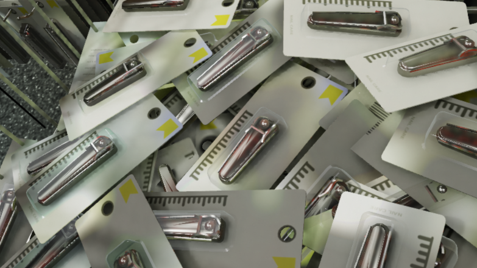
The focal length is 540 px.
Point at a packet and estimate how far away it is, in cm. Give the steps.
Position in the image: (113, 98)
Opposite edges: (64, 121), (200, 37)
Span in pixels = √((200 - 64)² + (121 - 37)²) = 160 px
Real span ≈ 12.1 cm
Depth = focal length × real span / span in pixels = 540 × 12.1 / 160 = 40.8 cm
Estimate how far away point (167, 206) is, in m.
0.35
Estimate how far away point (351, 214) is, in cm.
28.8
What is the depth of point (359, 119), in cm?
32.6
